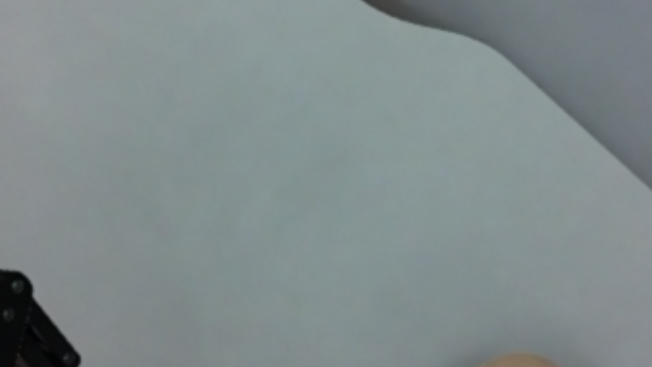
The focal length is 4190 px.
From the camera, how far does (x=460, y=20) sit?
1650 millimetres

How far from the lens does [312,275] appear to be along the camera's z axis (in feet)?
5.218

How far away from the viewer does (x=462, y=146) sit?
1618mm

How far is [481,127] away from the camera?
1622mm

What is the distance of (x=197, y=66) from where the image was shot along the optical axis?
1.626m

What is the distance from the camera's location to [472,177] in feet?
5.290

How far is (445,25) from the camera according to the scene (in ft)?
5.463

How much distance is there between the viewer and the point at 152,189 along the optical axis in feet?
5.256

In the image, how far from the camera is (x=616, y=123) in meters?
1.604

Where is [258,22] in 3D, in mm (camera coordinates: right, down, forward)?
(-26, -63, 1636)
